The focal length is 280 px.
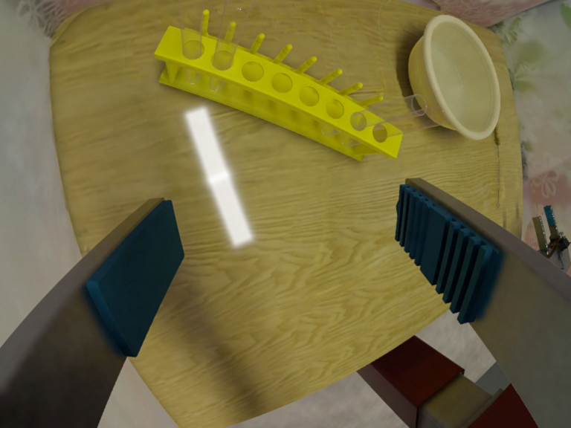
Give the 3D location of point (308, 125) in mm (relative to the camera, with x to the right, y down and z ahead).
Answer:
(31, -117, 352)

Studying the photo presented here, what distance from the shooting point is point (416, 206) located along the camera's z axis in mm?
74

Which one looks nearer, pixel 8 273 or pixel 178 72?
pixel 8 273

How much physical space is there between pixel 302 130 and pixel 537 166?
2.324 feet

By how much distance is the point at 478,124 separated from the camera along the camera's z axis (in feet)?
1.361

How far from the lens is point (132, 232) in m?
0.062

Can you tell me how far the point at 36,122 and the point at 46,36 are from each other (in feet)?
0.427

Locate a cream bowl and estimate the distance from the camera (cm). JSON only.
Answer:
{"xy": [454, 66], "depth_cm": 43.9}

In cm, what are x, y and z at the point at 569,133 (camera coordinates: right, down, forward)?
(70.1, -19.9, 40.4)

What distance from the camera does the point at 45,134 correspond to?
23.4 cm

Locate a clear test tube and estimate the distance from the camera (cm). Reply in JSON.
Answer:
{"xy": [416, 108], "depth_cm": 21.3}

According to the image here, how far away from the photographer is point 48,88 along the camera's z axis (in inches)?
9.44

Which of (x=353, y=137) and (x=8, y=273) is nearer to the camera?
(x=8, y=273)

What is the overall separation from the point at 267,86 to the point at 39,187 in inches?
10.30

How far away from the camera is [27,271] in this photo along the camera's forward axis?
14.9 centimetres

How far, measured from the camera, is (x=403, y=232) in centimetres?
8.5

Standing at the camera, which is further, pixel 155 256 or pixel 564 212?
pixel 564 212

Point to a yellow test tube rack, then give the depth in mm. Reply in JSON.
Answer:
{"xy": [271, 90], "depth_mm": 253}

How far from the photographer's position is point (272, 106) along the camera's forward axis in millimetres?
333

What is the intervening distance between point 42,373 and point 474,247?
81 mm
